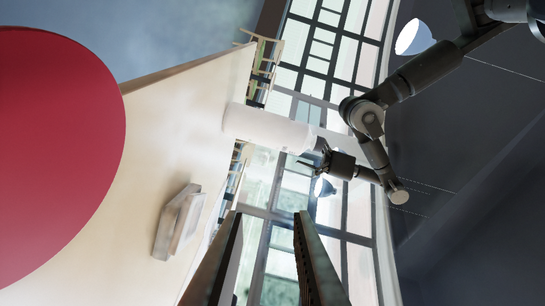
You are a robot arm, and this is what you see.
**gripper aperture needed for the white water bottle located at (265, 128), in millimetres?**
64 mm

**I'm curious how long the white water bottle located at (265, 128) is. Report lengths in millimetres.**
177 mm

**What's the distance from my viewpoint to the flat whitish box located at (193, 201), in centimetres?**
24.7 cm

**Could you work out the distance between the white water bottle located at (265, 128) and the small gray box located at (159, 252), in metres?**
0.255 m

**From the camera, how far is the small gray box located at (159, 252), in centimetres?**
23.9 cm

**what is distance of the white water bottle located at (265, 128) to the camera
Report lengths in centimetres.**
42.1 cm

